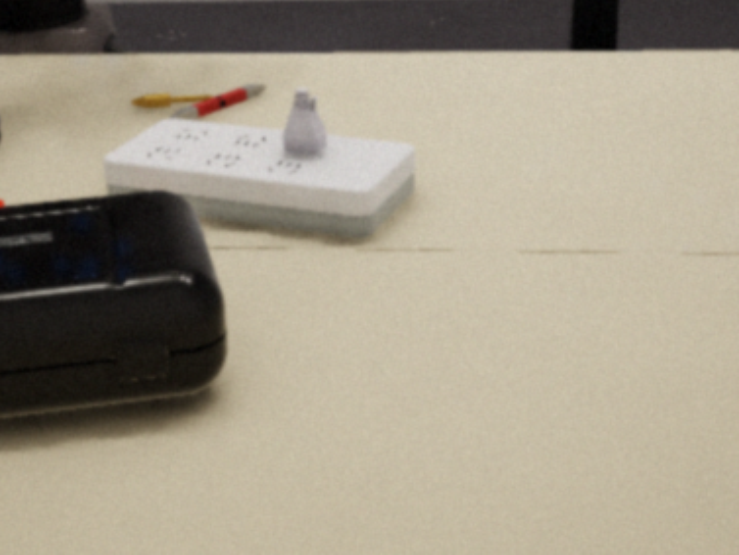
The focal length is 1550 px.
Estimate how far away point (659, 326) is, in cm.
77.8
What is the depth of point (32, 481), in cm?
67.1
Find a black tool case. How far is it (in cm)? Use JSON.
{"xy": [108, 283], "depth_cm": 70.7}
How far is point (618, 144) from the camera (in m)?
1.029
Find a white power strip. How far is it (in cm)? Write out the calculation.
Location: (177, 153)
Opposite edges: (104, 160), (413, 193)
Size in pixels = √((413 − 104)² + (193 − 160)²) = 311 px
Actual size ≈ 19.1 cm
Depth = focal length × actual size / size in pixels = 1550 × 19.1 / 311 = 95.2 cm
